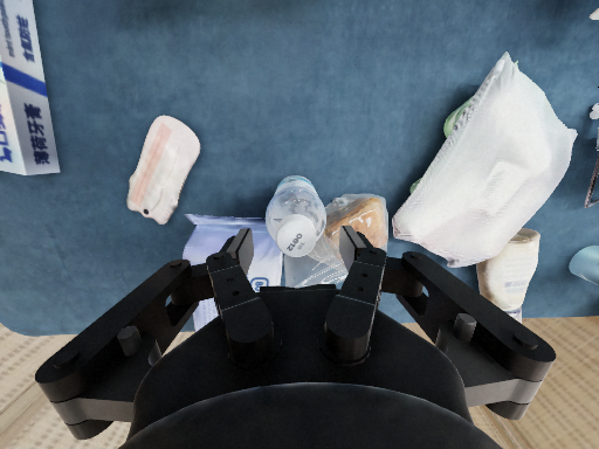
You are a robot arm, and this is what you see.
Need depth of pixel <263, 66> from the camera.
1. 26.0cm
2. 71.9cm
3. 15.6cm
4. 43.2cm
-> 1
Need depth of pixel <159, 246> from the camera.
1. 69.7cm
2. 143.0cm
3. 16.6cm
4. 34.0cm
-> 4
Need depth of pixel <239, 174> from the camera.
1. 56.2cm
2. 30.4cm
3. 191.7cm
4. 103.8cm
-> 2
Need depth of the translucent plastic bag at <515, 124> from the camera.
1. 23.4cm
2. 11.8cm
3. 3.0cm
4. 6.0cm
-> 1
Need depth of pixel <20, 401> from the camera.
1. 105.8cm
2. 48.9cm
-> 2
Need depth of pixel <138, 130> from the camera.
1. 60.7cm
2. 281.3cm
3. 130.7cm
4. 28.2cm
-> 4
